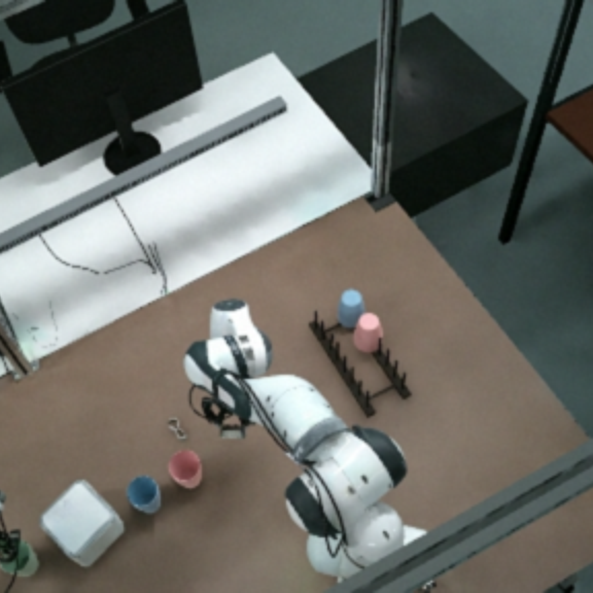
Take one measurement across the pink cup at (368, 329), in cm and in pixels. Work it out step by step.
True size ~ 11.4 cm
Edges: (368, 312), (368, 352)
Size in pixels = 352 - 312 = 40 px
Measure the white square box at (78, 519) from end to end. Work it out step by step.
True size ~ 17.2 cm
Edges: (57, 498), (106, 547)
Size in pixels = sqrt((106 - 57)**2 + (547 - 498)**2) = 69 px
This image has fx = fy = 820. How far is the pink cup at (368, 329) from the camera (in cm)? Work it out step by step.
Depth = focal length * true size / size in pixels = 820 * 11.4 / 40 = 233.7 cm
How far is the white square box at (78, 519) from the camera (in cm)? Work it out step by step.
Depth = focal length * true size / size in pixels = 820 * 17.2 / 69 = 204.4 cm
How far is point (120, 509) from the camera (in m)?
2.140
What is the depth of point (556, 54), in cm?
242.9
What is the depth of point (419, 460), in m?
2.106
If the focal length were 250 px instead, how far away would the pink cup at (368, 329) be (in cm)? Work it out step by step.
Depth = focal length * true size / size in pixels = 250 * 11.4 / 40 = 71.2 cm
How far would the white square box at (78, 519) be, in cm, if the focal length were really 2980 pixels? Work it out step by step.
Depth = focal length * true size / size in pixels = 2980 * 17.2 / 69 = 742.8 cm
